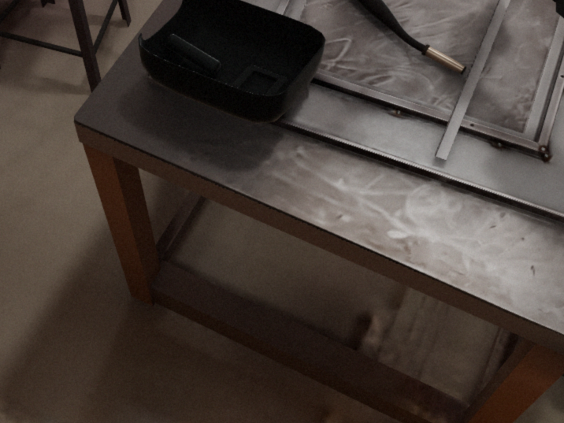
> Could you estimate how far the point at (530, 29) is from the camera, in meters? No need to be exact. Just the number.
1.5
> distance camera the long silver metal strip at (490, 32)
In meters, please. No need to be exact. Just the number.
1.5
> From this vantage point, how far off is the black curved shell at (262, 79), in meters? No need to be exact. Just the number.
1.4
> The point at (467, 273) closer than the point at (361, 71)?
Yes.
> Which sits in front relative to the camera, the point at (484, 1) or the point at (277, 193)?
point at (277, 193)
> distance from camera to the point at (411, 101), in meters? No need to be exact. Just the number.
1.4
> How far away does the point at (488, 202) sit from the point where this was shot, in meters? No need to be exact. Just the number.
1.3
